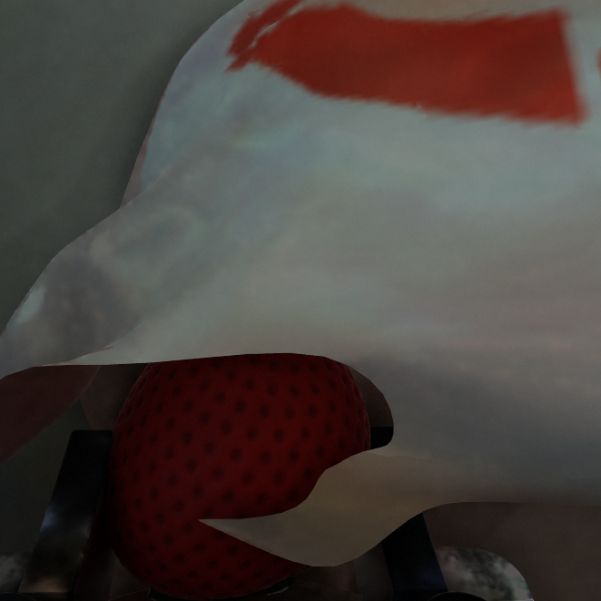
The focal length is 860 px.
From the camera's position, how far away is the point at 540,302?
0.102 meters

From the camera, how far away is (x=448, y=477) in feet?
0.359

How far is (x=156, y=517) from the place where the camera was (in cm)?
12.5

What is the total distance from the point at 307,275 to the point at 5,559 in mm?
57

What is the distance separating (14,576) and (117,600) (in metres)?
0.055

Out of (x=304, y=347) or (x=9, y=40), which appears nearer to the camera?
(x=304, y=347)

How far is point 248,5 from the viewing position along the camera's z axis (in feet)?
0.550

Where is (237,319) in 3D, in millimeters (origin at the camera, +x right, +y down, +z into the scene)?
(-8, 2, 112)

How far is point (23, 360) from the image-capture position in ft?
0.479

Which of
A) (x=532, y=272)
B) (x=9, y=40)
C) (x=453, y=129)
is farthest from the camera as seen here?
(x=9, y=40)

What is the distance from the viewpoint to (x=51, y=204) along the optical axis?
200 mm

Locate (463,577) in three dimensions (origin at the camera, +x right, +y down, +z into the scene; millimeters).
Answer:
(22, 37, 119)

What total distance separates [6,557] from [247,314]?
0.156ft

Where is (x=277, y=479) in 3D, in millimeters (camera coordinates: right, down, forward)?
(-3, 26, 124)

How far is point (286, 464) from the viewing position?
125 millimetres

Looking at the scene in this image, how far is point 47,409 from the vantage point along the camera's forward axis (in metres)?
0.118

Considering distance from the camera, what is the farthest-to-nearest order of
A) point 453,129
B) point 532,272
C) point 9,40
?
point 9,40 > point 453,129 > point 532,272

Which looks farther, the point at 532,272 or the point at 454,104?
the point at 454,104

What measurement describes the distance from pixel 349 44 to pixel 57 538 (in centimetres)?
8.8

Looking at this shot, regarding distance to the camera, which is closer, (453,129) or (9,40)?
(453,129)

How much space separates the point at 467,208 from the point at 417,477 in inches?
1.43

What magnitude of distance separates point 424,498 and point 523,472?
0.013m

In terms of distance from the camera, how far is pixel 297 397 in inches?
5.06
